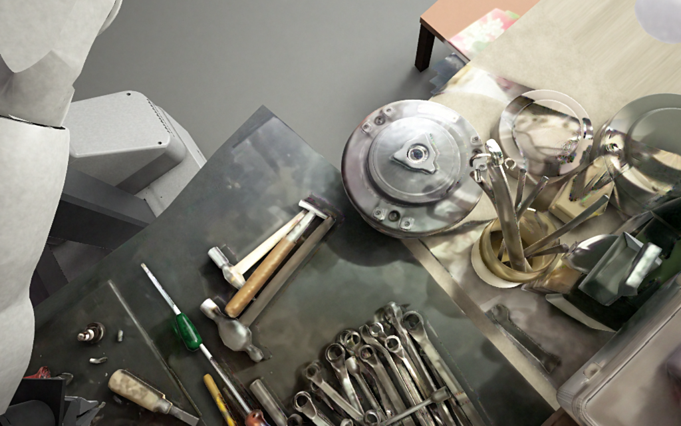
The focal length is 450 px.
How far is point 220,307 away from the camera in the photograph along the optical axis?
2.302ft

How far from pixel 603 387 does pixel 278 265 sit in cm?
44.9

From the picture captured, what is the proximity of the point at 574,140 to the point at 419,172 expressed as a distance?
267mm

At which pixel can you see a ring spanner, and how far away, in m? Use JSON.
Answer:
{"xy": [403, 333], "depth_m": 0.650}

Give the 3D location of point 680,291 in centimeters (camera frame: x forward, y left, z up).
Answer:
(49.8, -37.2, -8.6)

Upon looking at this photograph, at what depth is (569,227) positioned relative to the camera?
57.7cm

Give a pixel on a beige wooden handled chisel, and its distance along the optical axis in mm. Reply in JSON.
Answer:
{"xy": [132, 387], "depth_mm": 658}

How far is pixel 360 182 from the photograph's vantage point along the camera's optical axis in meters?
0.641

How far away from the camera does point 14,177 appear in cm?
33.9

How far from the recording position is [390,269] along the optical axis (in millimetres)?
692

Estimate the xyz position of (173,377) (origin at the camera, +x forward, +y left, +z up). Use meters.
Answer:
(0.682, 0.251, -0.247)

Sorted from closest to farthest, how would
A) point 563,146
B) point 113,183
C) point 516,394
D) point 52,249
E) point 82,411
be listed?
point 82,411, point 516,394, point 563,146, point 113,183, point 52,249

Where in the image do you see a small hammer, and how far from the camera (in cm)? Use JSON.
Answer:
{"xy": [255, 281], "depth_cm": 66.9}

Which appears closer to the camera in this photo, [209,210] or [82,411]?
[82,411]

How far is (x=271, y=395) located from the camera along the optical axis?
2.197 feet

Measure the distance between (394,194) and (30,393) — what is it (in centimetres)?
49.3

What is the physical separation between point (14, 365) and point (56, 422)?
0.478 feet

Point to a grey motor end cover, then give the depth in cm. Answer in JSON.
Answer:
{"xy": [408, 160], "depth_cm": 61.1}

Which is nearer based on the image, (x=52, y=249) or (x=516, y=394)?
(x=516, y=394)

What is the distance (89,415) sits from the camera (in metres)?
0.572

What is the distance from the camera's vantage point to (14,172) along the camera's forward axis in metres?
0.338
